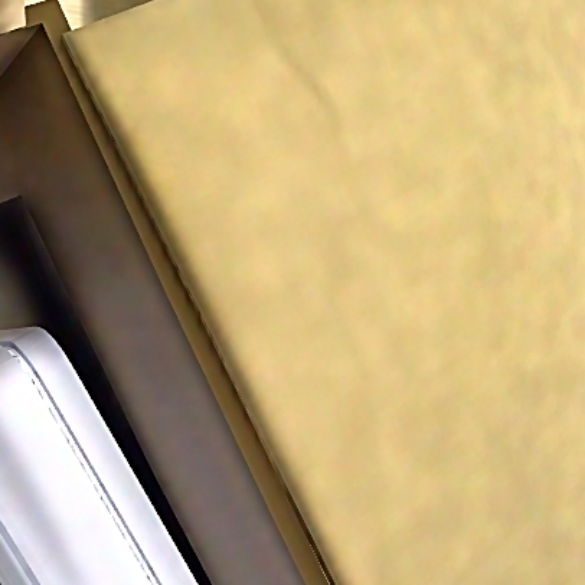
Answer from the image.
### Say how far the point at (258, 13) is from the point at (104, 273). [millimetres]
I'd say 84 mm.

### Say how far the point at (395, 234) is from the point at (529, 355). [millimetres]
I'd say 63 mm.

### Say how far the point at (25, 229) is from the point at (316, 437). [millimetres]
I'd say 120 mm.

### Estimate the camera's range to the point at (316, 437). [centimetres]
The depth is 21.7 cm.

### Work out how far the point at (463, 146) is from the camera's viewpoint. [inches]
The depth is 9.3 in.

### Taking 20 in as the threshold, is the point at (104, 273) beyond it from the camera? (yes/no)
No

